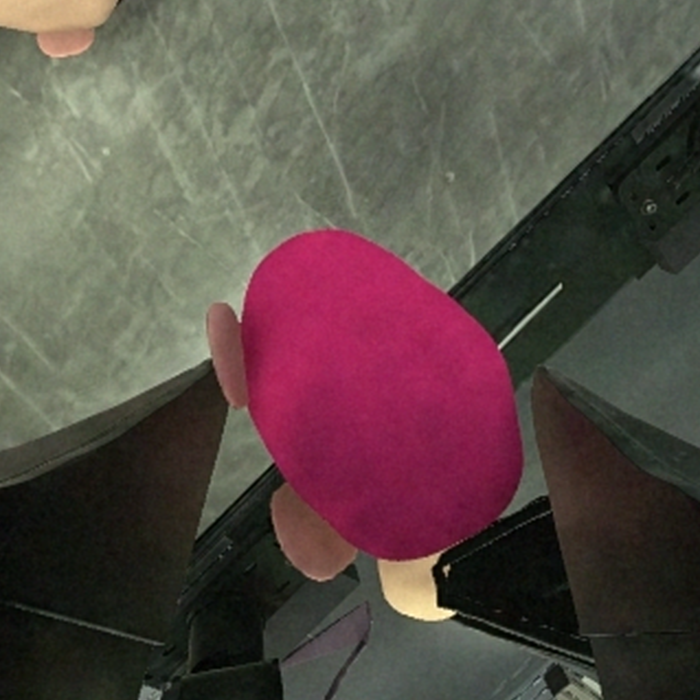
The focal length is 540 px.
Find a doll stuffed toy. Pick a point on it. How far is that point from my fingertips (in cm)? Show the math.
Where the fingertips would meet: at (377, 361), depth ≈ 14.2 cm
Doll stuffed toy: at (385, 396), depth ≈ 11.9 cm
Ahead = object depth − fingertip depth = 11.9 − 14.2 = -2.3 cm
Right of the fingertips ≈ 0.3 cm
Down from the fingertips ≈ 0.7 cm
Distance = √(ahead² + right² + down²) = √((-2.3)² + 0.3² + 0.7²) = 2.4 cm
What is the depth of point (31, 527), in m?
0.074
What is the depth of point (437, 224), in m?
0.442
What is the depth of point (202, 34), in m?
0.347
